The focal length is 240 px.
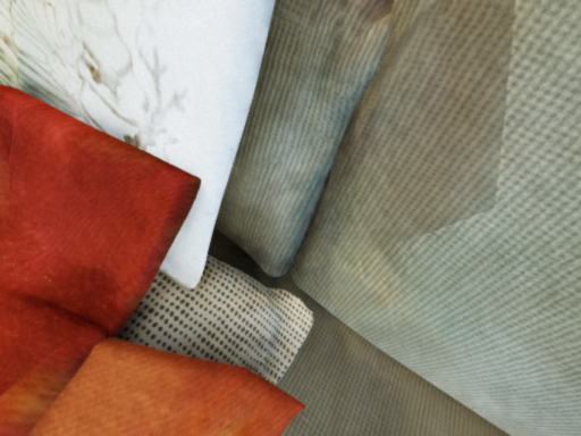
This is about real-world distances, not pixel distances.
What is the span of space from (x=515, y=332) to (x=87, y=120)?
0.46 m

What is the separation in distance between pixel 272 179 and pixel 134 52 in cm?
18.5

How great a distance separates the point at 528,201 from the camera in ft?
0.59

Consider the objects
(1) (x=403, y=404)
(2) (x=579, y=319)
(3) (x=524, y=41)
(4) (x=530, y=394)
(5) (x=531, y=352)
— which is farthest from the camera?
(1) (x=403, y=404)

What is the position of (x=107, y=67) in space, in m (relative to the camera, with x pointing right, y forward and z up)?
(-0.154, 0.205, 0.127)

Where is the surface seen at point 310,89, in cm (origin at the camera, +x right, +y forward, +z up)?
(2.0, 24.9, 13.2)

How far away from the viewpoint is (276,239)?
1.190 feet

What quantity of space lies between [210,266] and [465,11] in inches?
12.79

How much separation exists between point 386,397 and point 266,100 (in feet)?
1.44

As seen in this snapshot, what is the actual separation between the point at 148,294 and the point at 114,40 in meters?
0.23

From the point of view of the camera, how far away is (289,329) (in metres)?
0.30

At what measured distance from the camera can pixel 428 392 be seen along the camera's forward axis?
0.37 meters

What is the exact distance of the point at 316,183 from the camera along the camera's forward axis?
330 mm

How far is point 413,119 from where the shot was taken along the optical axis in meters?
0.21

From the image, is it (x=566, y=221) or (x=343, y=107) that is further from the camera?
(x=343, y=107)

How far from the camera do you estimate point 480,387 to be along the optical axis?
286 millimetres

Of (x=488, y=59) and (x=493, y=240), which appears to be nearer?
(x=488, y=59)

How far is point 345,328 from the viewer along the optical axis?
413 millimetres

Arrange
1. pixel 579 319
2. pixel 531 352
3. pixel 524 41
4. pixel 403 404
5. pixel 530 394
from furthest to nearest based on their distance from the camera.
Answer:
pixel 403 404, pixel 530 394, pixel 531 352, pixel 579 319, pixel 524 41

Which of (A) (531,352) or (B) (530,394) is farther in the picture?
(B) (530,394)

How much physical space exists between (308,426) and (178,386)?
8.92 inches

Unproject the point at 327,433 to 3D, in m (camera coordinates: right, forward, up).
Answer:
(0.049, 0.323, -0.286)

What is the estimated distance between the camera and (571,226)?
0.17m
